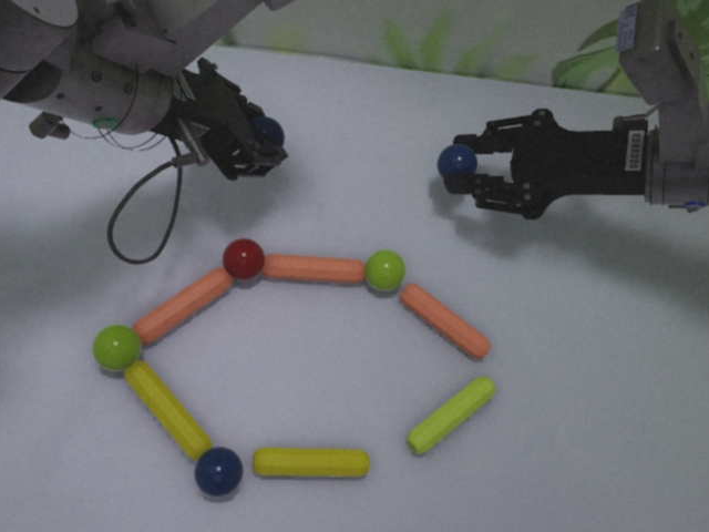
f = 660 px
closest between the orange stick at x=274, y=263 and the blue ball at x=228, y=470 = The blue ball
closer to camera (the lime green stick at x=418, y=436 vs pixel x=640, y=7) = Pixel x=640, y=7
measured depth of the green ball at x=391, y=272 = 52 centimetres
distant one of pixel x=439, y=304, pixel x=187, y=81 = Pixel x=439, y=304
pixel x=65, y=31/the yellow stick at x=167, y=400 closer to camera = Pixel x=65, y=31
pixel x=571, y=182 distance to camera = 51 centimetres
